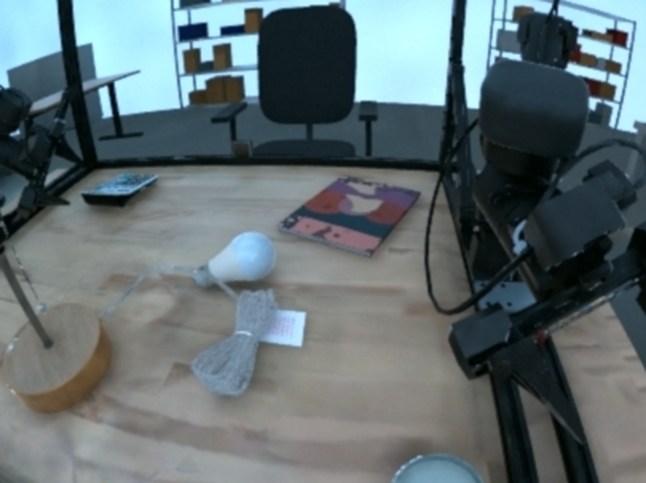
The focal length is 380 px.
Looking at this photo, would you say the spot at (386, 439) is nearer to the camera than the bundled clear lamp cord located at (243, 349)? Write 1 for yes and 0 for no.
=> 1
Find the depth of the lamp stand located at (72, 332). In mm, please. Number only.
=> 351
Judging from the image, how far is the lamp stand located at (72, 332) from the white lightbulb located at (256, 247) in mm? Number only.
=> 238
Which is nearer to the camera, would you say: the spot at (78, 227) or the white lightbulb located at (256, 247)?
=> white lightbulb located at (256, 247)
In this picture, how far from the camera is the spot at (318, 259) in mm? Number only.
=> 507
How far away from the viewer does the spot at (504, 184) sit in mm? Number only.
=> 249
What is the depth value of the spot at (137, 247) in mm? Number only.
=> 549
